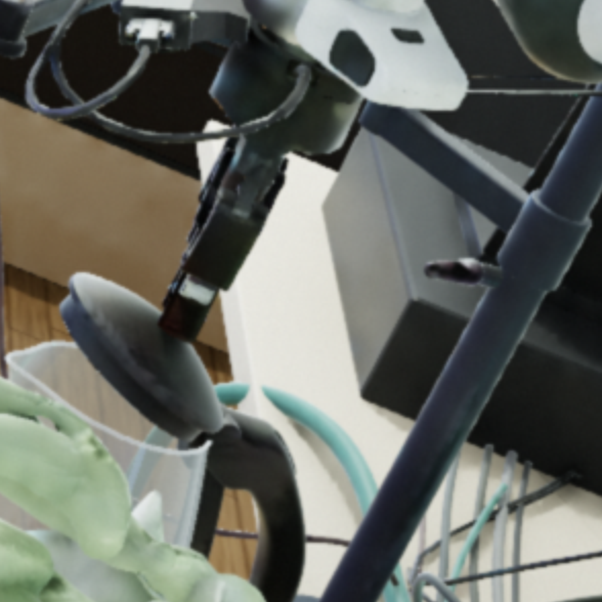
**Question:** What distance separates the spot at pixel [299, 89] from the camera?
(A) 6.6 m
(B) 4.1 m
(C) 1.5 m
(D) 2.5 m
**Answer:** (D)

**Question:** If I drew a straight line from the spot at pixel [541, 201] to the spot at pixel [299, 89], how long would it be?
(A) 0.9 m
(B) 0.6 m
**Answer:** (B)

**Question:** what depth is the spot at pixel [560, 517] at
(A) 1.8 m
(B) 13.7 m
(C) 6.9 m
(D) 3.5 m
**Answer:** (D)

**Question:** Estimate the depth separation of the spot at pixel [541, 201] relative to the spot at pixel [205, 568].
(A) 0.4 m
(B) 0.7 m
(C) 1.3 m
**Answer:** (B)

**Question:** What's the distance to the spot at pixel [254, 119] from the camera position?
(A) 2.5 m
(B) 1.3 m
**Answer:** (A)

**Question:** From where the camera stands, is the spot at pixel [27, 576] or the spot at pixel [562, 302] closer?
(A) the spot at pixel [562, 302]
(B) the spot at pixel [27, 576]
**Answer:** (B)

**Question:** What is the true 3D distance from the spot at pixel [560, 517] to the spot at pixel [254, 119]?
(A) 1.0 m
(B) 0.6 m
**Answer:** (A)

